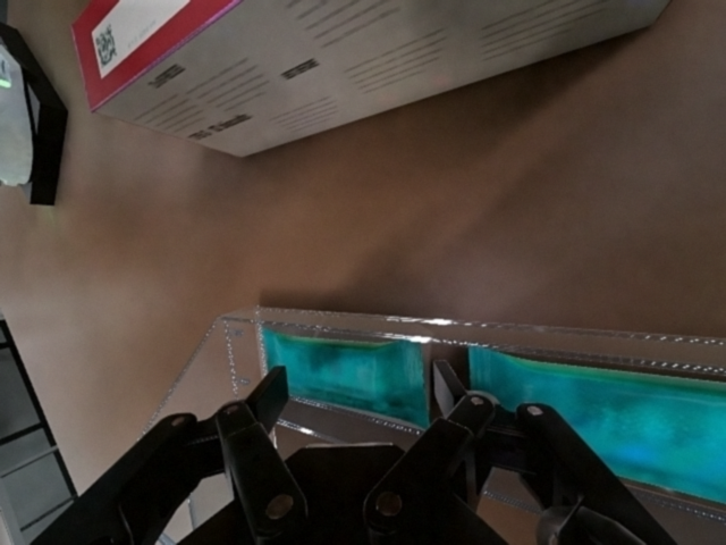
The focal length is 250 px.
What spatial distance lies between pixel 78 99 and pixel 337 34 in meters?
0.442

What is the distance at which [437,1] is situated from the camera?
80mm

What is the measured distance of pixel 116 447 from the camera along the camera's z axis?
0.428 metres

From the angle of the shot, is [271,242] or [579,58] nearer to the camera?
[579,58]

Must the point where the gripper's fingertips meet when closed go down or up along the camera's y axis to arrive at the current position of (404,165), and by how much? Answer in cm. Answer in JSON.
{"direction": "up", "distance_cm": 12.5}

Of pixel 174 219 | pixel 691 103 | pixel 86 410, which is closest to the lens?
pixel 691 103

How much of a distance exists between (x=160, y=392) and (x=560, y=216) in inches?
17.79

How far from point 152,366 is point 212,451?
31.9 centimetres

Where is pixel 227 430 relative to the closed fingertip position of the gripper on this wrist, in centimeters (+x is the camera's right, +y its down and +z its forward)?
(-4.8, -0.5, -7.0)

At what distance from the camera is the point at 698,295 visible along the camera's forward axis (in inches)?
3.95

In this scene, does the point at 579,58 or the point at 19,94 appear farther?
the point at 19,94

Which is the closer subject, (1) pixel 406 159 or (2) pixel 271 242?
(1) pixel 406 159

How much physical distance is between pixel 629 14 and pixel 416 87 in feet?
0.254

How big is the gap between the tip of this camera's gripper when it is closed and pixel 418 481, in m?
0.099

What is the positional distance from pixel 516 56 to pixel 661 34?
0.050 metres

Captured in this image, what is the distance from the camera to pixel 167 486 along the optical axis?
3.71 inches

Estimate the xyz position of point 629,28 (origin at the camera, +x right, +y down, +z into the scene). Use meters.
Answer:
(0.103, -0.094, 0.097)

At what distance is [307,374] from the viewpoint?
0.170 metres

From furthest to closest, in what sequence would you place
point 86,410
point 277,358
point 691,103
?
point 86,410, point 277,358, point 691,103

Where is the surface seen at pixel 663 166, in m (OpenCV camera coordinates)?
(0.120, -0.043, 0.100)

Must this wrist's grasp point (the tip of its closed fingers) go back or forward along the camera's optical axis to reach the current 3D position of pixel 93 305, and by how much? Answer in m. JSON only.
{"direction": "forward", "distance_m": 0.228}

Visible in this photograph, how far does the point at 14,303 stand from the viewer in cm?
61.8

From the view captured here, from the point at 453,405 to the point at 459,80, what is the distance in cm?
15.2

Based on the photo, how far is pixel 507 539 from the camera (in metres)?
0.148

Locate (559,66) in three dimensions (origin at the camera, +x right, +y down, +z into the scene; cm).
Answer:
(8.7, -9.1, 11.0)

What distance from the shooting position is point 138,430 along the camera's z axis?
374mm

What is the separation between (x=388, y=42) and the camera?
0.312ft
